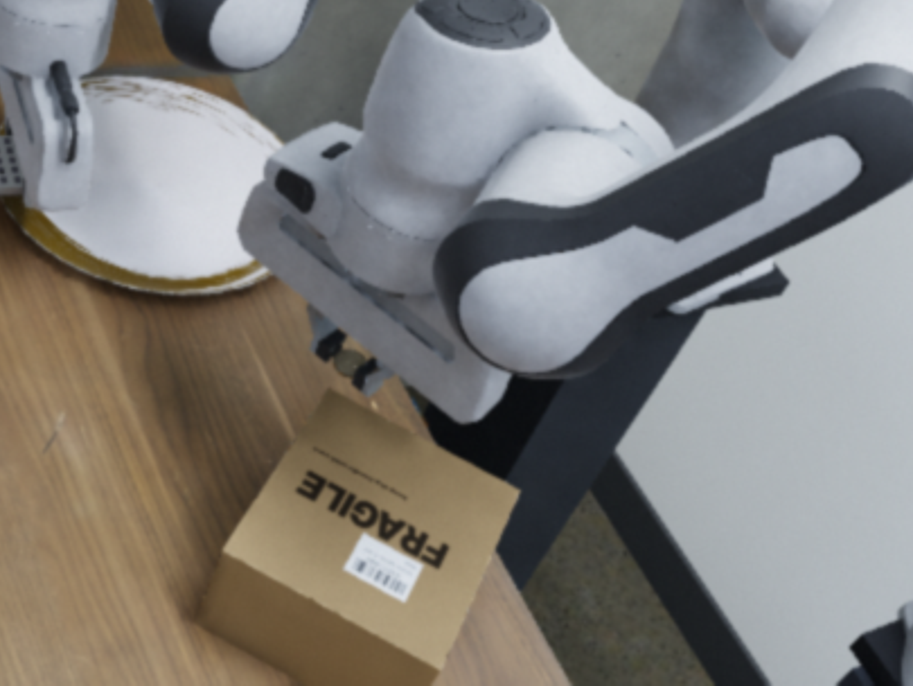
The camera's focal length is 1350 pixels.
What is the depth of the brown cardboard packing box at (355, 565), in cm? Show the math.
Actual size ≈ 17.4 cm
Endpoints: (295, 679), (423, 438)
Size in the image = √((423 − 295)² + (679 − 438)²) = 273 px
Depth = focal length × actual size ÷ size in the image = 1350 × 17.4 ÷ 273 = 86.0 cm
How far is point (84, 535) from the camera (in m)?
0.87
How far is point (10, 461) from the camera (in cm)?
89.1
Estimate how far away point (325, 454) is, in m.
0.87
